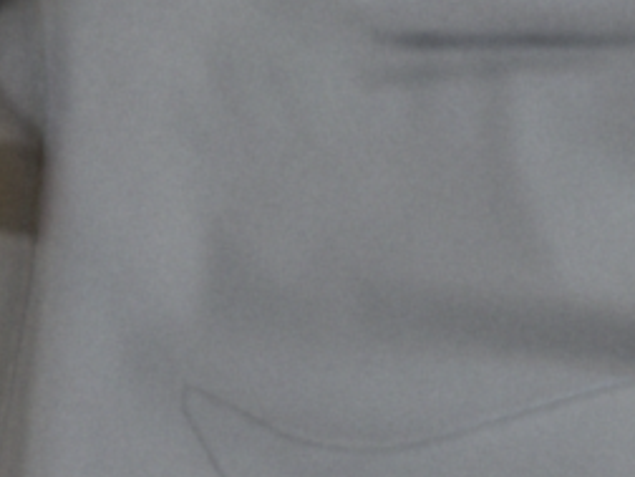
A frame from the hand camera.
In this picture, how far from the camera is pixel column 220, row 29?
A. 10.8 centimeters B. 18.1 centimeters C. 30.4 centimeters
C. 30.4 centimeters
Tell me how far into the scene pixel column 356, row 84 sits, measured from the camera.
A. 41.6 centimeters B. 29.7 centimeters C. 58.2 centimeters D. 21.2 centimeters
B. 29.7 centimeters
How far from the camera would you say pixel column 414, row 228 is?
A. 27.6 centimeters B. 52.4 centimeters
A. 27.6 centimeters
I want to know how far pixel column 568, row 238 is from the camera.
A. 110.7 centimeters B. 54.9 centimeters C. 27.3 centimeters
C. 27.3 centimeters
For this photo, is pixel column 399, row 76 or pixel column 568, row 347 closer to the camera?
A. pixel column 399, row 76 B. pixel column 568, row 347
B. pixel column 568, row 347
